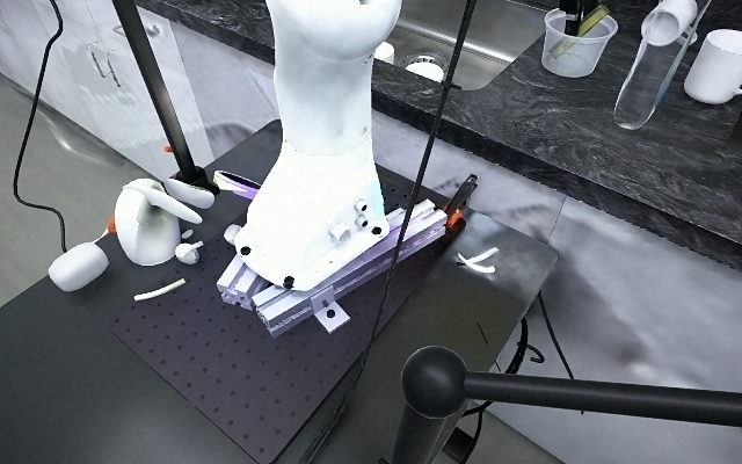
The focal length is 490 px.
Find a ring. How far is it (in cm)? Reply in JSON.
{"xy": [245, 187], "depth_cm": 69.4}
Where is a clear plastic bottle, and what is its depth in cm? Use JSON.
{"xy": [662, 64], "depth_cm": 65.0}
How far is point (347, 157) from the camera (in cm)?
57.6
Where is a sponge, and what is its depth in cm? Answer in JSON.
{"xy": [587, 22], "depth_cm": 78.1}
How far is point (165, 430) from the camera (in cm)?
56.9
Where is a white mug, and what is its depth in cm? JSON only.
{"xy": [719, 52], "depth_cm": 72.6}
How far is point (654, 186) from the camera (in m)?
0.659
